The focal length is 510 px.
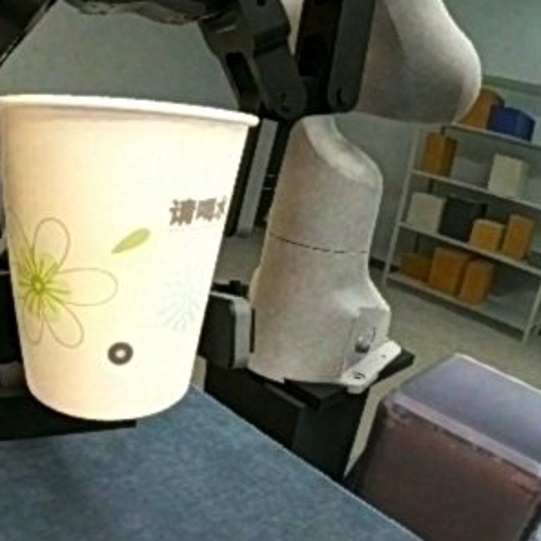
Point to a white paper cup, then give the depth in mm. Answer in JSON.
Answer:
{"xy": [95, 272], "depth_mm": 115}

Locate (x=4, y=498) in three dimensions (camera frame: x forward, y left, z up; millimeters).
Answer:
(294, 185, -150)

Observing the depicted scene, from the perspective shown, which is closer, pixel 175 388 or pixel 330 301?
pixel 175 388

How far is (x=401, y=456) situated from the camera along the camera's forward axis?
474 millimetres

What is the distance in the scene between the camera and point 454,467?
0.436 metres

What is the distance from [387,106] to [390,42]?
0.220ft

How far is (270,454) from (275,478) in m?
0.031

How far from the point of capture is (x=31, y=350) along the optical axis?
129 mm

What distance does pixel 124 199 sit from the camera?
0.363ft

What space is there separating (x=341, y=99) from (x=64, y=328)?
10.3cm

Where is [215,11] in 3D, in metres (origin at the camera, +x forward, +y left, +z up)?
(0.130, 0.015, 0.072)

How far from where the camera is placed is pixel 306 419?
504 mm

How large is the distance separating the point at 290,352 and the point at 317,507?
18.9 cm

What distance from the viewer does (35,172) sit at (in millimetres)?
108

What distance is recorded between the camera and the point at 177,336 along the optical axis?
0.445 ft

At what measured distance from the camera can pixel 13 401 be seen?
0.245 m
